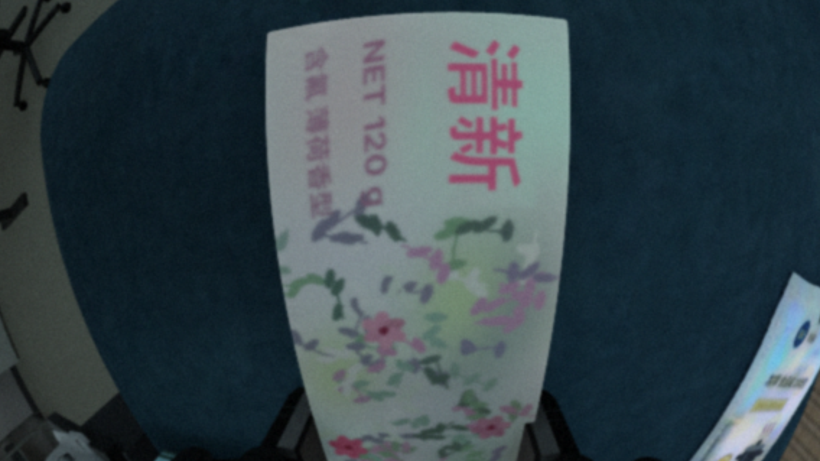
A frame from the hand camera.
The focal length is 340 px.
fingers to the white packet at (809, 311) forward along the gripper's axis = 5.1 cm
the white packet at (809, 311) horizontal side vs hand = right
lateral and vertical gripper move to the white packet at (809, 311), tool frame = right by 31.3 cm, down by 2.0 cm
